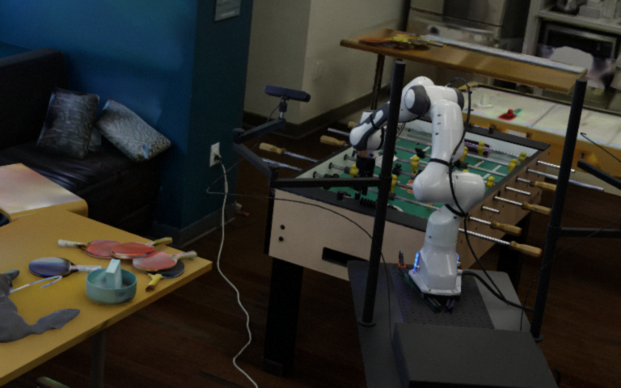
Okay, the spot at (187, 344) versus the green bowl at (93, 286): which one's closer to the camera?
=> The green bowl at (93, 286)
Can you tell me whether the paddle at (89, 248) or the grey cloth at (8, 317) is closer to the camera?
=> The grey cloth
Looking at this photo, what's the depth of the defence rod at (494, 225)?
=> 4.81 metres
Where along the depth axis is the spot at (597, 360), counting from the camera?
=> 5.58 metres
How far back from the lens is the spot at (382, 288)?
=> 4.24 metres
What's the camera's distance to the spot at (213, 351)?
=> 5.31 metres
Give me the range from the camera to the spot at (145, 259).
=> 4.23 metres
